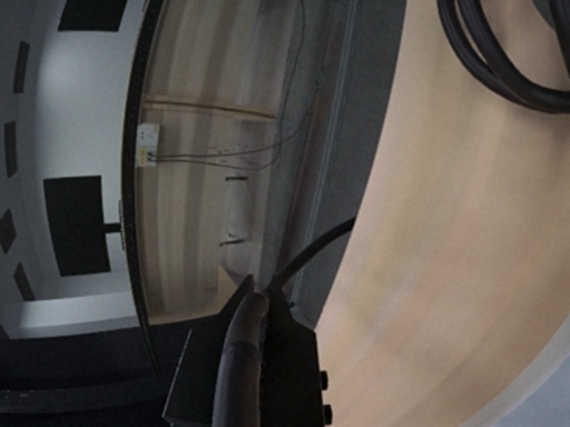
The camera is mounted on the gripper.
camera range to the spot at [222, 315] - 2.5 inches
the spot at [442, 0] / the spot at [222, 315] distance - 5.0 inches
range to the spot at [442, 0] - 2.0 inches
true distance the spot at [277, 404] to the spot at [182, 360] - 0.9 inches
the spot at [291, 274] distance from the spot at [282, 370] - 3.1 inches
camera depth of the spot at [282, 370] - 1.8 inches
the spot at [291, 274]/the spot at [182, 360] closer to camera - the spot at [182, 360]
